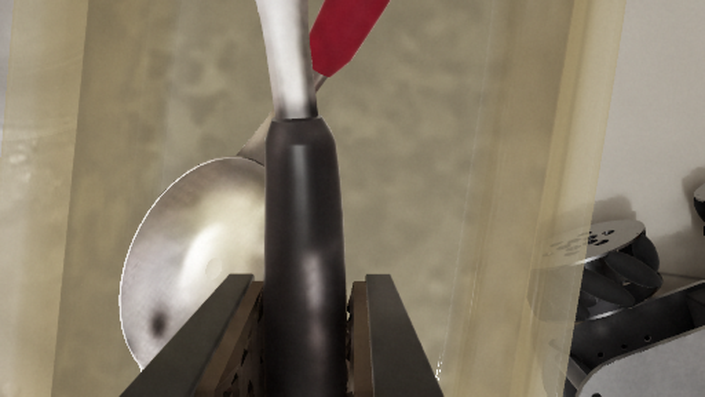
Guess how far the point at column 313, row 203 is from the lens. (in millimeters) 100
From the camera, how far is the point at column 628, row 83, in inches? 42.1
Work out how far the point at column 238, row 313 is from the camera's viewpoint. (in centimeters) 9.9
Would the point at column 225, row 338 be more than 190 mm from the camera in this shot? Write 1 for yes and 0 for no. 0
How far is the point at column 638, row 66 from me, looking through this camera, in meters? 1.066
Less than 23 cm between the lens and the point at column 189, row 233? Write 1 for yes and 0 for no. 1
